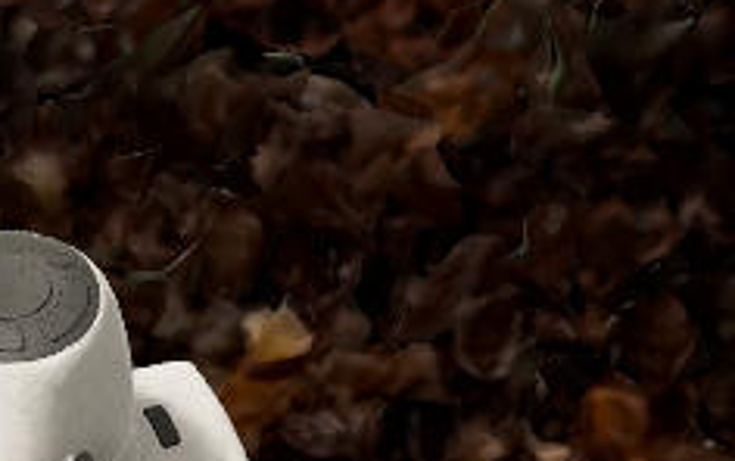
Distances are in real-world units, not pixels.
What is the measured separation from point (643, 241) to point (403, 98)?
153 millimetres

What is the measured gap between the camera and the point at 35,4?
2.02 metres

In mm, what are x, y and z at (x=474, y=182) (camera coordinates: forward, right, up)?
(1930, 56, 25)

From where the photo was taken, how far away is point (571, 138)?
1.92 meters

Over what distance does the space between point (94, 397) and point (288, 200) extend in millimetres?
450

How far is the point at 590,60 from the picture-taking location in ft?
6.38

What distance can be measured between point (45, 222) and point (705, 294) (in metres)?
0.34

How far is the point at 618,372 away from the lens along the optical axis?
6.191ft

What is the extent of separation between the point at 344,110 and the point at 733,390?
0.820 ft

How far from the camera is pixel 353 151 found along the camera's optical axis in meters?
1.91

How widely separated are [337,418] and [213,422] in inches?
10.64

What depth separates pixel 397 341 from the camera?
1.86m

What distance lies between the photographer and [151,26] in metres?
2.00

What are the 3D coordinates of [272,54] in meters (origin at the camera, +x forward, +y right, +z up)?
(1.992, -0.051, 0.094)

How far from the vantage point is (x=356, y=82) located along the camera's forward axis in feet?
6.45

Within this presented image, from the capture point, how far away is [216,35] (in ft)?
6.65

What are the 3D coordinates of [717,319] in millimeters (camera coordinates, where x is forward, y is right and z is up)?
(1913, 180, -46)
